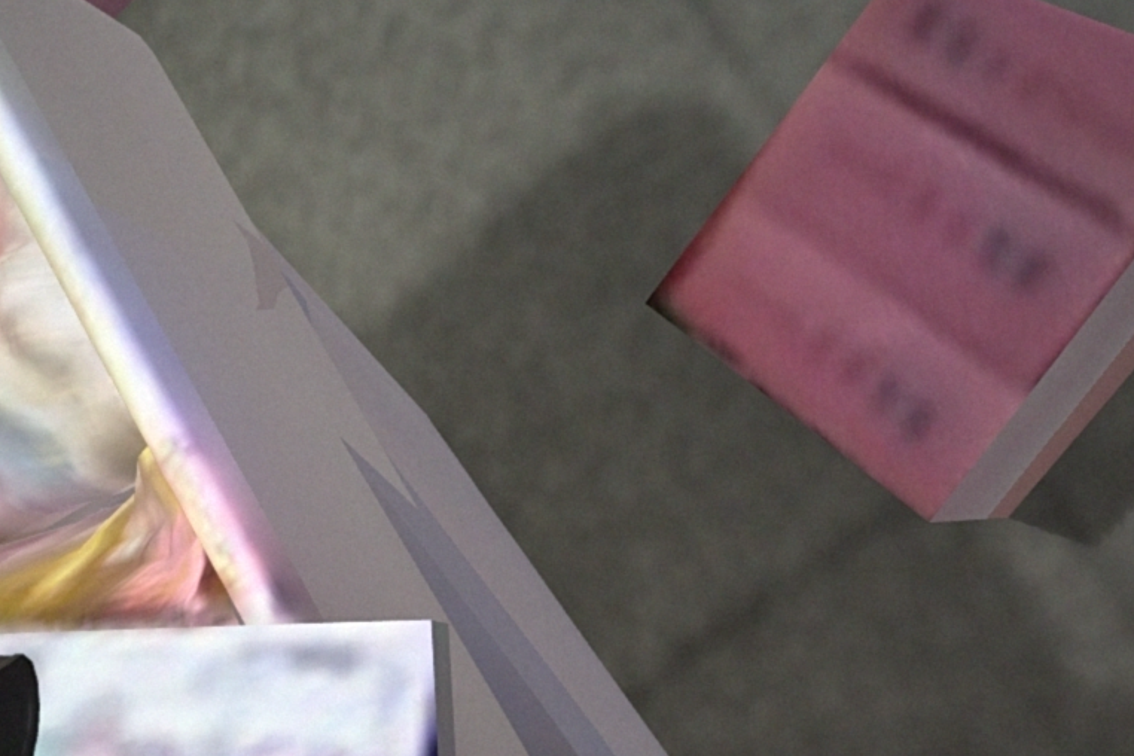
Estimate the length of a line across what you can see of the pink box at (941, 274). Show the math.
Physical size ≈ 8.4 cm
Edges: (818, 435), (1128, 32)
Apparent size = √((1128 − 818)² + (435 − 32)²) = 508 px
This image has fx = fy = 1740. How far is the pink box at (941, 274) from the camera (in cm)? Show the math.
Distance = focal length × physical size / apparent size = 1740 × 8.4 / 508 = 28.8 cm
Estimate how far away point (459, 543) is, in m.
0.30
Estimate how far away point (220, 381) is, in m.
0.25
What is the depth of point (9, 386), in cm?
27.9
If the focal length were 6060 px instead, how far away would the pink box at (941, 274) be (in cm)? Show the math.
Distance = focal length × physical size / apparent size = 6060 × 8.4 / 508 = 100.2 cm
